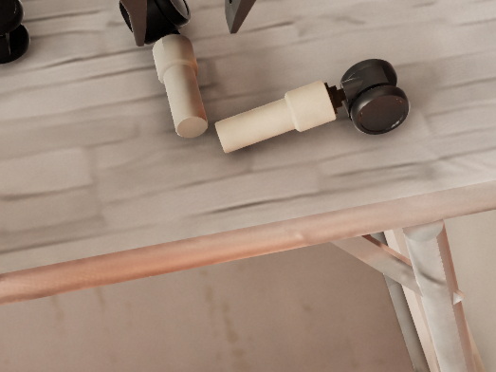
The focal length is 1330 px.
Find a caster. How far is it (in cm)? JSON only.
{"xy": [171, 12], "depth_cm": 67.2}
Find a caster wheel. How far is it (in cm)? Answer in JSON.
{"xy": [367, 111], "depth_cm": 63.9}
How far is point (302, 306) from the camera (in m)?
1.164
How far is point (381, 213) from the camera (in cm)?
63.2
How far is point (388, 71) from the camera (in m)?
0.652
